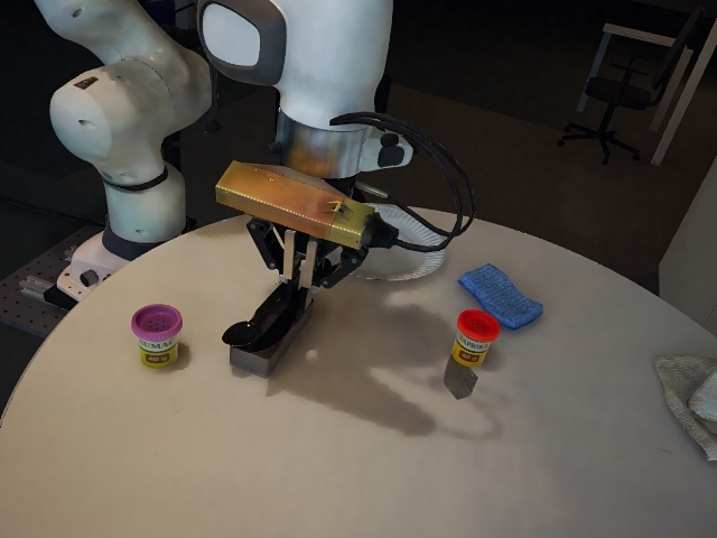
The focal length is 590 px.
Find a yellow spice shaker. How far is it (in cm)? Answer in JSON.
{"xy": [472, 356], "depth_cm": 70.8}
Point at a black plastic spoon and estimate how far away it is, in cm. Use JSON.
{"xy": [244, 330], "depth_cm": 66.5}
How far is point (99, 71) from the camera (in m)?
0.712
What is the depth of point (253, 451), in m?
0.574
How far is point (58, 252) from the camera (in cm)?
109.1
